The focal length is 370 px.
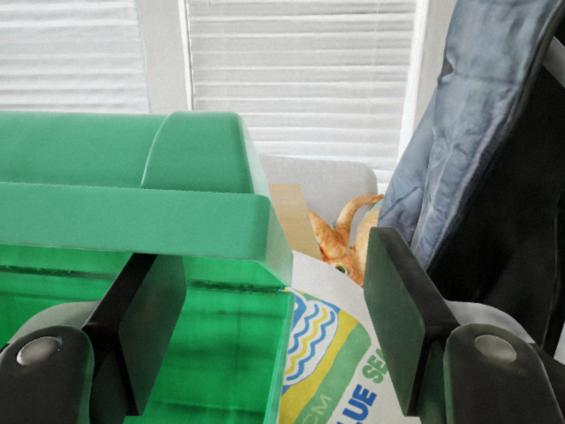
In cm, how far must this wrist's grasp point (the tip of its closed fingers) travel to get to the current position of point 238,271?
4.6

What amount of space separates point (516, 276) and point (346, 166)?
83.4 cm

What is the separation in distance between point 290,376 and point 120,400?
0.432ft

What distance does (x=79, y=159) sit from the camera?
8.0cm

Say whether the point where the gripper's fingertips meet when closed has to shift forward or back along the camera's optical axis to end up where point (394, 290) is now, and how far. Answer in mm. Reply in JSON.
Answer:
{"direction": "back", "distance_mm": 25}

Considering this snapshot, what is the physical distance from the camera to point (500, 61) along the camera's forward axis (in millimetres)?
281

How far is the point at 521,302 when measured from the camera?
1.666 ft

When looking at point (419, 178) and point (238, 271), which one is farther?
point (419, 178)

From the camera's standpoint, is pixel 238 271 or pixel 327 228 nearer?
pixel 238 271

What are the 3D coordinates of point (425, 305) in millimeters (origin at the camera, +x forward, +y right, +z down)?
(62, 24, 16)

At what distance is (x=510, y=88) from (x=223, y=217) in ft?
0.96

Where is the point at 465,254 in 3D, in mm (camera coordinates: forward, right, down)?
(549, 274, 64)

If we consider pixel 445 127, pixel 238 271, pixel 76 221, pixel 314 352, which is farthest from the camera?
pixel 445 127

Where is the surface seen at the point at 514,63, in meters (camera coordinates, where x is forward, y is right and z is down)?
(0.273, 0.172, -0.110)

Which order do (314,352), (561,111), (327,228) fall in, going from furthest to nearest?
(327,228), (561,111), (314,352)

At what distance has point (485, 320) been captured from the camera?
0.06 metres

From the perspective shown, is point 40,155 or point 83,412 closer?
point 83,412

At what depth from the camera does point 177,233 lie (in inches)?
2.69

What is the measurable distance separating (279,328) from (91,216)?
0.09 meters

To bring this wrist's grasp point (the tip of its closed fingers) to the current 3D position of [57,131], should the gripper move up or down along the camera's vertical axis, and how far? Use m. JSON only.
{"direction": "up", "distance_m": 0.030}

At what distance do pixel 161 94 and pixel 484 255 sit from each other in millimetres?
1286

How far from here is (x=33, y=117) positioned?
0.09 metres

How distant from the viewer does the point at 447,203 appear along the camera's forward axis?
0.33m

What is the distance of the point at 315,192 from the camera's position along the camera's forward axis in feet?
4.21

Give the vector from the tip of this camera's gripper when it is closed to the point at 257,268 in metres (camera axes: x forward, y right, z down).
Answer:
(0.042, -0.008, 0.011)

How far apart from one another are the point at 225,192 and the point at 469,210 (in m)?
0.30

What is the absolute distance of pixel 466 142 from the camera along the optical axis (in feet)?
1.00
